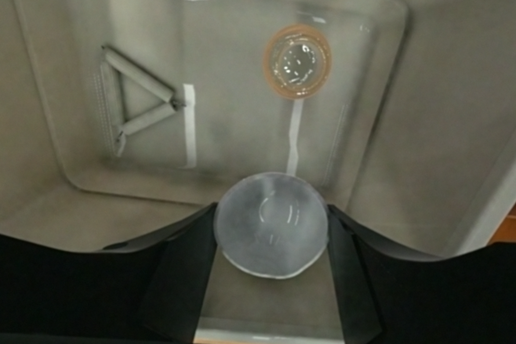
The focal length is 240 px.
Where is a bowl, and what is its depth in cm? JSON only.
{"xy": [267, 231], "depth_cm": 15.3}
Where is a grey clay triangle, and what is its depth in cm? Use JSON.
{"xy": [106, 55], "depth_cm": 19.2}
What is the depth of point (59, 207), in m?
0.19
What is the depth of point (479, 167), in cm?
10.0
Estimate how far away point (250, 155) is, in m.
0.24
